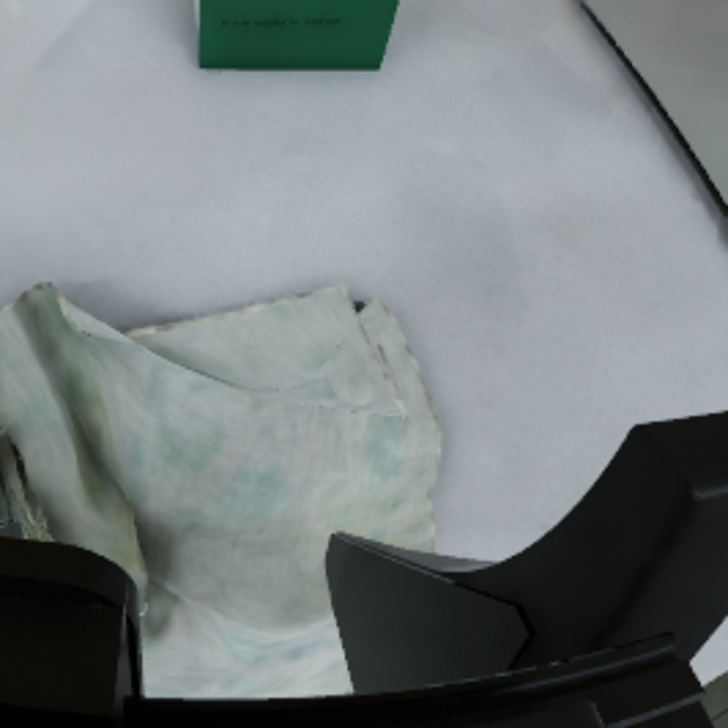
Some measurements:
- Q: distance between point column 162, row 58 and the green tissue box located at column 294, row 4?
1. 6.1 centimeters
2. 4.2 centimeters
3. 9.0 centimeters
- 3
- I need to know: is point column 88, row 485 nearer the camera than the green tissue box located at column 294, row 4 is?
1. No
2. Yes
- 2
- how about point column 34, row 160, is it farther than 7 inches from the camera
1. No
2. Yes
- 2
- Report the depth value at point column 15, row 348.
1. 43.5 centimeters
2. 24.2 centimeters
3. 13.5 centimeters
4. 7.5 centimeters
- 2
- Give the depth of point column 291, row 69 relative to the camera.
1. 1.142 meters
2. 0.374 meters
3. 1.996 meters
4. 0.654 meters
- 2
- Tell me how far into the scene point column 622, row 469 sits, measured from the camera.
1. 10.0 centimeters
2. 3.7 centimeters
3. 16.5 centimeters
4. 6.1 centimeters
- 4
